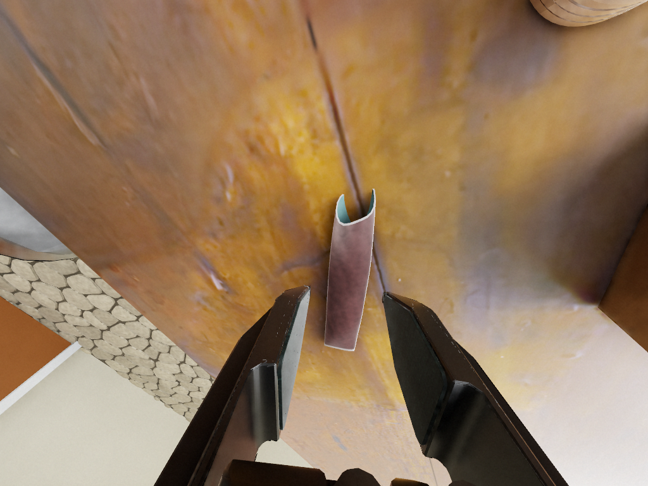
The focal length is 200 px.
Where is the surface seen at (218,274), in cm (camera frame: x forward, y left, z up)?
(12.1, 6.4, -1.9)

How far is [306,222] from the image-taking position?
0.10 m

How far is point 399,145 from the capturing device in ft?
0.26

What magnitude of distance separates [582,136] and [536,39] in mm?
38

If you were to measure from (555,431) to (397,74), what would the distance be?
321 millimetres

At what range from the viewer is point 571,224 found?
3.46 inches

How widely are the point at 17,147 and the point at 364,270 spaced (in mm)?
171

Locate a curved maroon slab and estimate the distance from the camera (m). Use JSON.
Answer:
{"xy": [348, 307], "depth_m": 0.114}

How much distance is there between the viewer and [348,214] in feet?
0.31

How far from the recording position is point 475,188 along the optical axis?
3.29 inches

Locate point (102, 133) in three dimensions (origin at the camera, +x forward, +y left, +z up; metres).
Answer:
(0.085, 0.095, 0.047)

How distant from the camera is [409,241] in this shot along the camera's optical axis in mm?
99

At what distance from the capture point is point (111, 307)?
134.8 centimetres

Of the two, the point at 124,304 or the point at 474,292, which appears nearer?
the point at 474,292

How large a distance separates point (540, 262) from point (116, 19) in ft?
0.65

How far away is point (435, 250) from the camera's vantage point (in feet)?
0.33

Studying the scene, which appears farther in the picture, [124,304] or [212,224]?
[124,304]

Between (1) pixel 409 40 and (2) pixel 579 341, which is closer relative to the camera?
(1) pixel 409 40
